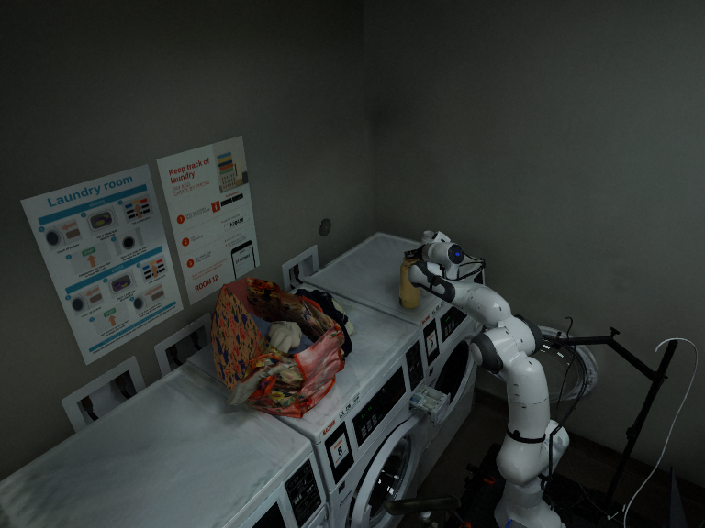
- Quick one: the open detergent drawer seen at [436, 407] nearer the lens than the spot at [12, 290]? Format: JSON
- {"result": false}
- Quick one: the spot at [193, 309] nearer the lens than the spot at [704, 434]? Format: JSON
- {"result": true}
- Quick one: the spot at [688, 23] nearer the lens than the spot at [654, 302]? Format: JSON
- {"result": true}
- Please estimate how far the open detergent drawer seen at [436, 407] lies from the spot at [640, 395]. In m, please. Format: JSON
- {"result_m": 1.21}
